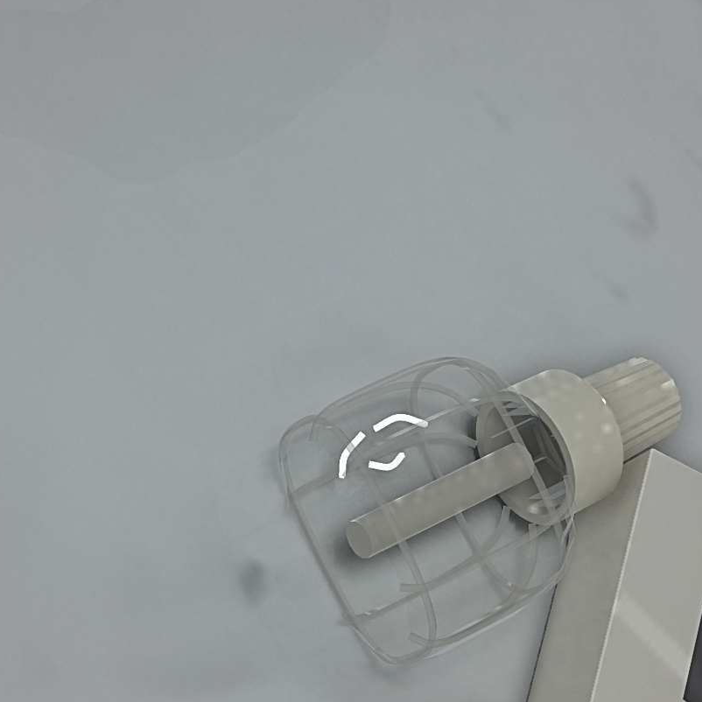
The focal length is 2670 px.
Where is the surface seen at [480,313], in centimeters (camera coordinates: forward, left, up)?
(49.2, -2.4, 0.7)

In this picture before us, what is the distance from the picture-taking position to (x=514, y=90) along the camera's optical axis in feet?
1.69

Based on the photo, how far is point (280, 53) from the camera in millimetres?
491

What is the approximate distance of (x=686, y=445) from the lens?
0.50 metres

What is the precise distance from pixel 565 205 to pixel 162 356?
94mm

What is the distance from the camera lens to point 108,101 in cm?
47.0

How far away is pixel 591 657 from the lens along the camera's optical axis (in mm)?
452

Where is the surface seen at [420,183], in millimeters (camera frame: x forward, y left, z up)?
(496, -13, 31)

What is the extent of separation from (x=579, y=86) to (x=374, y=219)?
59 millimetres

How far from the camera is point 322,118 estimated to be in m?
0.49

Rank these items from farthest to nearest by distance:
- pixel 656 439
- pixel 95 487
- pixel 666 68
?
pixel 666 68 > pixel 656 439 > pixel 95 487

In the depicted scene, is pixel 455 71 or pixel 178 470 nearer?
pixel 178 470

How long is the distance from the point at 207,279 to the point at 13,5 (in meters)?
0.06

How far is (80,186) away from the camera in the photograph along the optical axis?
462mm

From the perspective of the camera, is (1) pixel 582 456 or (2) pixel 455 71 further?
(2) pixel 455 71

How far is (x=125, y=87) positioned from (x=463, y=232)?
7.0cm

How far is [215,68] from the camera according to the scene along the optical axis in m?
0.48
